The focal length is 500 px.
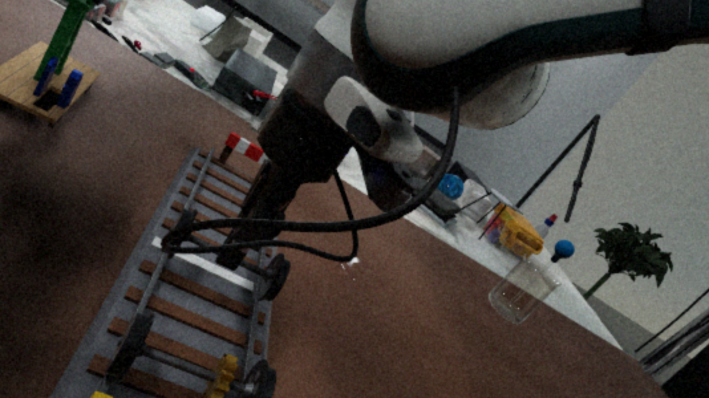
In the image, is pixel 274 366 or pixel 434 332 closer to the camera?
pixel 274 366

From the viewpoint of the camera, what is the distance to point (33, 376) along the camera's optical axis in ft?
1.180

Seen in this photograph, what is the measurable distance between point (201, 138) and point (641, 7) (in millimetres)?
728

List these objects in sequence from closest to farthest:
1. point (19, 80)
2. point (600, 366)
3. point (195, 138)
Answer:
point (19, 80)
point (195, 138)
point (600, 366)

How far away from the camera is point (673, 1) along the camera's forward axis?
22.4cm

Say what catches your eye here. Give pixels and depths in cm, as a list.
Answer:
- clear glass beaker (514, 296): 99.7 cm
- wooden platform (23, 69): 63.6 cm
- black wheelset (266, 285): 50.3 cm
- blue sphere (566, 248): 89.7 cm

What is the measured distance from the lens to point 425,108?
28.2 cm

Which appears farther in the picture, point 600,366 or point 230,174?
point 600,366

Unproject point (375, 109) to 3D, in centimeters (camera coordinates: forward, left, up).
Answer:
(38.1, -1.6, 6.8)

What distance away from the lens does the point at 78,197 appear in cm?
54.4

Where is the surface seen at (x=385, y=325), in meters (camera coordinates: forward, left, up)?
(0.711, -0.045, -0.181)

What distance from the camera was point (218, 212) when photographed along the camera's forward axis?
666mm

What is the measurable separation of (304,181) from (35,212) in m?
0.272

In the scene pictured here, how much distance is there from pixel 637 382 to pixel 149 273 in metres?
1.214

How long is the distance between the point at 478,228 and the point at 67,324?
1.285m

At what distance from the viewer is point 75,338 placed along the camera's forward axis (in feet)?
1.322

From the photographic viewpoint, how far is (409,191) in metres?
0.418

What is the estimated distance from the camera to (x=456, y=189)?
5.036 feet
